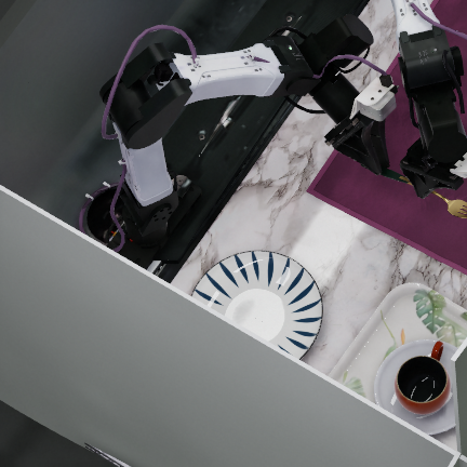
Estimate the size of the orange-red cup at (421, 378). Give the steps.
True span ~ 8.7 cm
Opposite edges: (417, 355), (427, 413)
Span in pixels = sqrt((427 - 417)**2 + (413 - 355)**2) = 59 px
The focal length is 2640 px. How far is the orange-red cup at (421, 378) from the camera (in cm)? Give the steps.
Depth = focal length * true span / span in pixels = 2640 * 8.7 / 59 = 389.3 cm
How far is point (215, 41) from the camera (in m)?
4.165
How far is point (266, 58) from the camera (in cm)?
375.9
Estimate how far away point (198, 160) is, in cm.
407.9
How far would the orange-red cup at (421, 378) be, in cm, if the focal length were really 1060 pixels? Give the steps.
Depth = focal length * true span / span in pixels = 1060 * 8.7 / 59 = 156.3 cm
